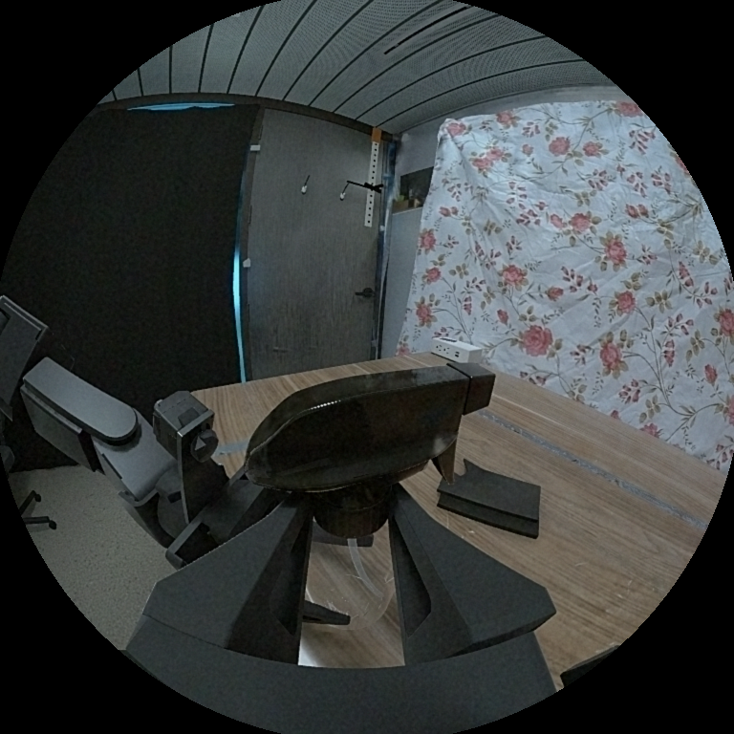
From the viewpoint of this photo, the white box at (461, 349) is 26.6 inches away.
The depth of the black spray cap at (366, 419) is 2.9 inches.
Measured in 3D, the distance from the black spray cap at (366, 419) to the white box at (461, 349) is 25.8 inches.
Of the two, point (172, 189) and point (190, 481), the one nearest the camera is point (190, 481).
